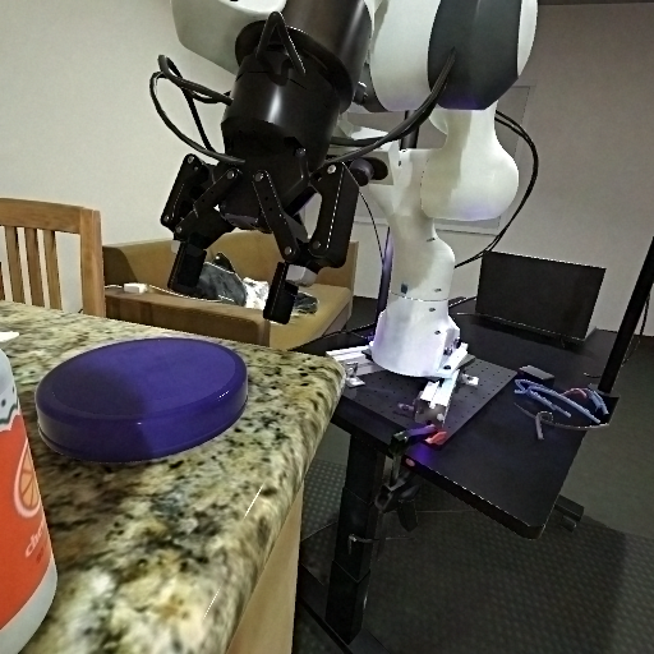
(1) Pick the nearer of point (72, 546) and the wooden chair @ (53, 221).
Solution: Point (72, 546), by the look of it.
(2) Distance between the wooden chair @ (53, 221) and the black screen @ (548, 308) please
Use centimetres.
Solution: About 137 centimetres apart.
(3) Is the camera closer to point (97, 239) than to the black screen @ (548, 308)?
Solution: Yes
(4) Point (276, 424) — depth (centimetres)?
Solution: I'd say 22 centimetres.
